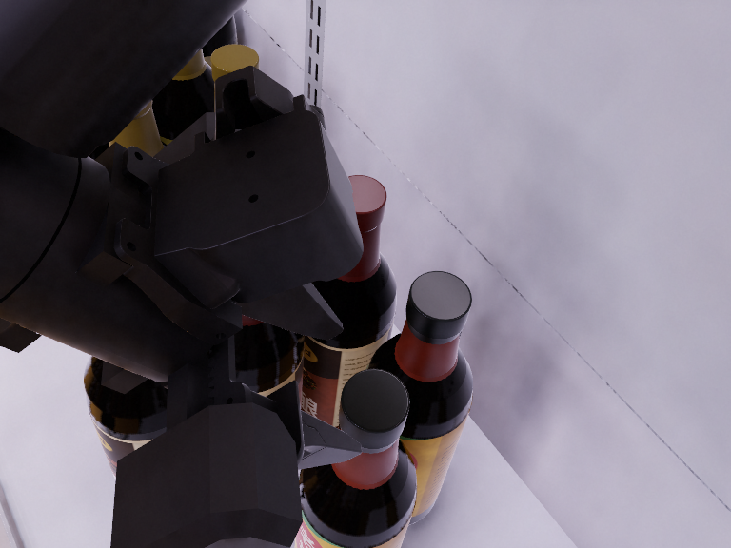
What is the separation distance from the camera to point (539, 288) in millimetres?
462

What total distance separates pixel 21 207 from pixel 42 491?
0.413 meters

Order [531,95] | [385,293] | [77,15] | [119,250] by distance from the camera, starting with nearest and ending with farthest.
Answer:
[77,15] < [119,250] < [531,95] < [385,293]

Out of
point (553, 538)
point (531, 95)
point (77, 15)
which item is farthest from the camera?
point (553, 538)

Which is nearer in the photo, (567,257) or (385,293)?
(567,257)

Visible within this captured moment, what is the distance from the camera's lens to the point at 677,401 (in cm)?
39.7

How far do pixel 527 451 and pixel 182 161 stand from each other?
402 millimetres

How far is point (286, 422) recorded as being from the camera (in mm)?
240

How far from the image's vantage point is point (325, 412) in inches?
21.11

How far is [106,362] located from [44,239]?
0.071 metres

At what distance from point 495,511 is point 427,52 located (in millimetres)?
343

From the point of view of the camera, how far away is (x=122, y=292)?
220mm

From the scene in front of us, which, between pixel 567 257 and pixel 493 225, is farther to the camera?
pixel 493 225

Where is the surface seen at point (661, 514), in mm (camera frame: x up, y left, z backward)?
(-148, -182, -446)

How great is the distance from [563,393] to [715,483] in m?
0.111

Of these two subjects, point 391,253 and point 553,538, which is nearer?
point 553,538

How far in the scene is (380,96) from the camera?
1.744ft

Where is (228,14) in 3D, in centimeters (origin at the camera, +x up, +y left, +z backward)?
(6.5, 3.4, -18.1)

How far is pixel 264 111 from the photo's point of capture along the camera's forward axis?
0.235 meters

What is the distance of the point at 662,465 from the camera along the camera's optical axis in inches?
16.85

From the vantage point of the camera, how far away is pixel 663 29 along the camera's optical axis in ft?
1.036

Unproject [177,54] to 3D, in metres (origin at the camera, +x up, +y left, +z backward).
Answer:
(0.054, 0.047, -0.180)

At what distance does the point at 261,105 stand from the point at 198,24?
0.059 meters
